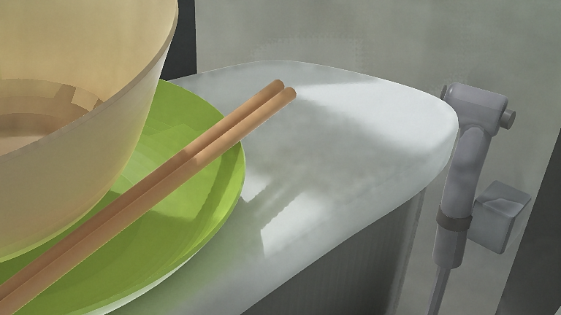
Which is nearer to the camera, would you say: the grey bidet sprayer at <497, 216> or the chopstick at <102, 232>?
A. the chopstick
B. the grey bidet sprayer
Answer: A
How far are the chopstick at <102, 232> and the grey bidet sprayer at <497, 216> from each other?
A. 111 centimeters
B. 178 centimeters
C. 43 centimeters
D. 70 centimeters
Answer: C
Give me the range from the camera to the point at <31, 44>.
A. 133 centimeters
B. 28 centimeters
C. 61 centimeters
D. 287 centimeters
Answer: B
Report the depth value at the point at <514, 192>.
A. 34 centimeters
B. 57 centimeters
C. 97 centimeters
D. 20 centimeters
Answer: B
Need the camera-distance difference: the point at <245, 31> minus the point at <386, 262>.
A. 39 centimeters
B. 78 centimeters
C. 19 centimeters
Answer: A
